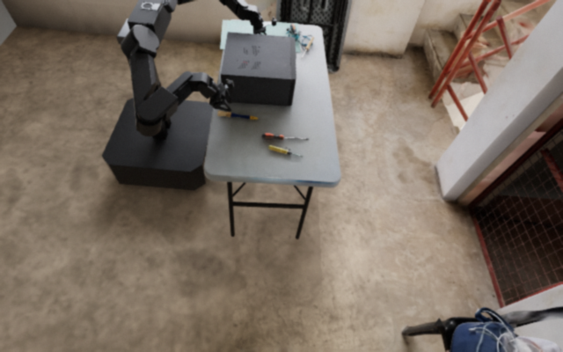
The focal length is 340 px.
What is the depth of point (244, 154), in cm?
152.9
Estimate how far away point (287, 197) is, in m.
2.254
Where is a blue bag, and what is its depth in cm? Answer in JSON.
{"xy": [484, 343], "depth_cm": 128.5}
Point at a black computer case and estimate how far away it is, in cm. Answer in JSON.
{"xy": [253, 77], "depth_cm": 157.8}
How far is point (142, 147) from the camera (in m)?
2.088
